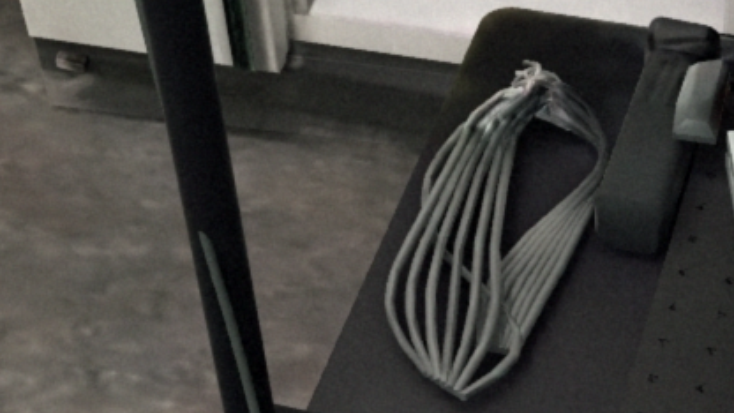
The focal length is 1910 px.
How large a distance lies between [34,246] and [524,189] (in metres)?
1.199

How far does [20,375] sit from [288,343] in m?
0.291

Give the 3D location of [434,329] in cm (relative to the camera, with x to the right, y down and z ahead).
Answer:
(3.6, 6.5, 101.8)

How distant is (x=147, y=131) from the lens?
232.9 cm

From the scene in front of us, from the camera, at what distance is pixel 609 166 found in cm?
107.0

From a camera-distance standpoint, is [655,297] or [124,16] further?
[124,16]

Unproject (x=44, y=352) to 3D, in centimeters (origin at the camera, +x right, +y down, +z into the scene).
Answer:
(-35.1, 15.9, 209.5)

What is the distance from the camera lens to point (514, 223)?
109.0cm

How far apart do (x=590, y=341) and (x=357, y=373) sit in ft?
0.413

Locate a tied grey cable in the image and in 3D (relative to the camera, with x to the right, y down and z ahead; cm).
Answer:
[509, 113], at (8.3, -5.4, 111.9)

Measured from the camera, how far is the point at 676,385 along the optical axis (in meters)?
0.980

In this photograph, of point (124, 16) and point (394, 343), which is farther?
point (124, 16)

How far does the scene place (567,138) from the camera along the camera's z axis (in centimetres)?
113.6

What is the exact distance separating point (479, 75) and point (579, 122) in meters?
0.087

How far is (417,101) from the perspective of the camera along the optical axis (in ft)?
7.244

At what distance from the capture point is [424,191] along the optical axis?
1.096 m

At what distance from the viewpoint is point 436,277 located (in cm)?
104.1

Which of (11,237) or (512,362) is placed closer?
(512,362)
